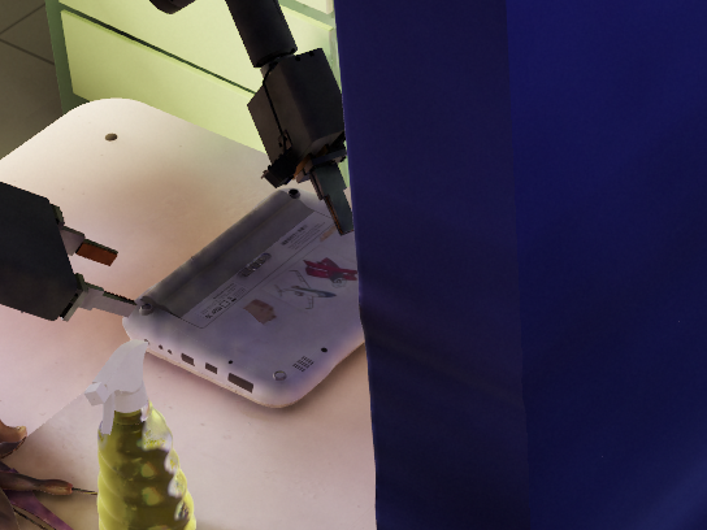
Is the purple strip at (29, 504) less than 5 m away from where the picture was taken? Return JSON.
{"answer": true}
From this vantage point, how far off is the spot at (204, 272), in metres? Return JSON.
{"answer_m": 2.84}
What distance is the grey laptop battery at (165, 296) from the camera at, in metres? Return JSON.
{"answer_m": 2.81}
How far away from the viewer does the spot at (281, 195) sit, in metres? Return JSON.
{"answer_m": 2.92}
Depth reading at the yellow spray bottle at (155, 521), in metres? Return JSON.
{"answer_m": 2.54}
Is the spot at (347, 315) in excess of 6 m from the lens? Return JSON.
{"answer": false}
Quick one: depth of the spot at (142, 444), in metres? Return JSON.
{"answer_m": 2.50}
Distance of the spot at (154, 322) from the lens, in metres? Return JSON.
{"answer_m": 2.79}
